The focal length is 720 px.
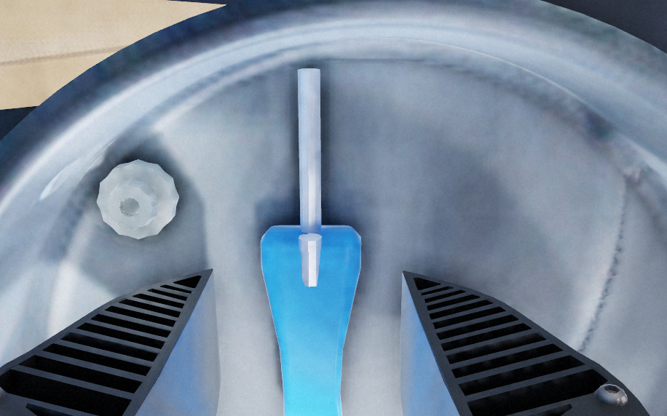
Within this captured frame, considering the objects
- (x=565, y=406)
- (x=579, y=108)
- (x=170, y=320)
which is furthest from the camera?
(x=579, y=108)

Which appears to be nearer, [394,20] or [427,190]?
[394,20]

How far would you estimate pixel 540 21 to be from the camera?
93 mm

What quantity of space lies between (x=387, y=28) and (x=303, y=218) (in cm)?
4.7

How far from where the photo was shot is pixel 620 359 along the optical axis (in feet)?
0.494

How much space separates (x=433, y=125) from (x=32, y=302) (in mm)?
87

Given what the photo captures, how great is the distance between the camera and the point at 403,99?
0.136 meters

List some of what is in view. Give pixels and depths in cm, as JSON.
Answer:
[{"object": "small nut", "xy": [127, 212], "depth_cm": 13.4}]

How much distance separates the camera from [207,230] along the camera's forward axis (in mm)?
143

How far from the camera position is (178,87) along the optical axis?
126 millimetres

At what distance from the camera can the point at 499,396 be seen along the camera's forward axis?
0.093 meters

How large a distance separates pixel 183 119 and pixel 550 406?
0.277 feet

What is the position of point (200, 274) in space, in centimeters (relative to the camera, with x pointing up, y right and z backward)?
(-1.2, -2.3, -12.7)

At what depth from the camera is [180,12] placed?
25.63 inches

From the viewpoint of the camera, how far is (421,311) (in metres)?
0.114

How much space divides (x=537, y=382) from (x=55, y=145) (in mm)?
73

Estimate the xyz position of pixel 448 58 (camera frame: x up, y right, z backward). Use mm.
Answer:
(27, 21, -133)

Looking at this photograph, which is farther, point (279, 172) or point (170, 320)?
point (279, 172)
